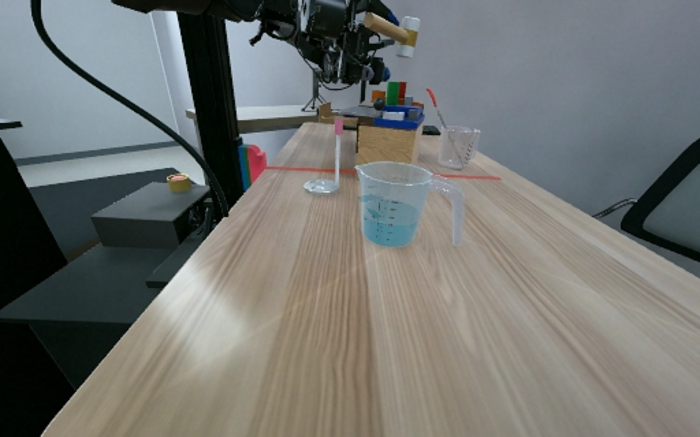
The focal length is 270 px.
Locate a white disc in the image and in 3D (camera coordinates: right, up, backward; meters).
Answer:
[328,189], at (-0.038, 0.053, -0.495)

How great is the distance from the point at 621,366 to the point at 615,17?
1.056 m

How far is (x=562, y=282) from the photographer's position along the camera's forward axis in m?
0.307

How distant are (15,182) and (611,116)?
64.67 inches

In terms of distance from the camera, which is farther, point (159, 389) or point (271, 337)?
point (271, 337)

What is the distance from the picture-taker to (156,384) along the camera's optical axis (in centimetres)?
18.7

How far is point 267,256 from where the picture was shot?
32.2cm

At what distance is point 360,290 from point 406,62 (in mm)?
1259

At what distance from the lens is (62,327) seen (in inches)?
20.70

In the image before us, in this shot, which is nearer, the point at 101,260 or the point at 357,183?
the point at 357,183

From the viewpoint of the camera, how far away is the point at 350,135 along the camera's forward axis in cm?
97.9

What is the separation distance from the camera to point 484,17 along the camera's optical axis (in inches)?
39.01

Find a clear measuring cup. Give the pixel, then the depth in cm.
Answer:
(399, 189), 30.1 cm

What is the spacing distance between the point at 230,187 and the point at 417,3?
3.646ft

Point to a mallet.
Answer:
(404, 51)

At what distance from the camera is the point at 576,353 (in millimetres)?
226

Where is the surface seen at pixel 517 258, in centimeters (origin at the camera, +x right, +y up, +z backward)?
(21.1, -5.1, -34.3)

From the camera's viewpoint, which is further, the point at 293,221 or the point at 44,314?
the point at 44,314

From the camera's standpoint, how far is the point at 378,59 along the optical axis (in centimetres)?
65.3

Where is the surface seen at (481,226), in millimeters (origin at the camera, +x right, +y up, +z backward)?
(202, -12, -417)
